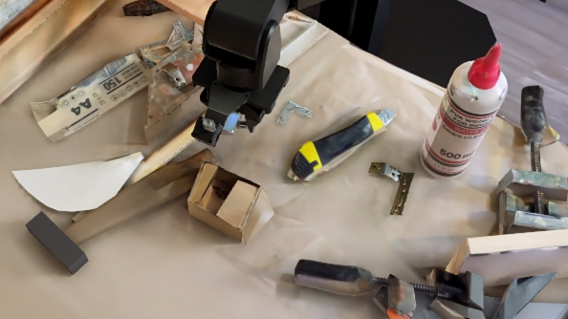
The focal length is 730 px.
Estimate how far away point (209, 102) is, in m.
0.831
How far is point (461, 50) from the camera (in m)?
1.870
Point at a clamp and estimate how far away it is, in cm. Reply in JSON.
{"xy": [444, 309], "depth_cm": 81.0}
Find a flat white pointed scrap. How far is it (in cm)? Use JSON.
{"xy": [85, 180], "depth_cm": 92.6}
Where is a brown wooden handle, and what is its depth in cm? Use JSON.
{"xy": [164, 178], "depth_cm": 91.4}
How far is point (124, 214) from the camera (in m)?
0.890
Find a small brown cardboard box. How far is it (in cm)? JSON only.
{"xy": [244, 219], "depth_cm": 86.7}
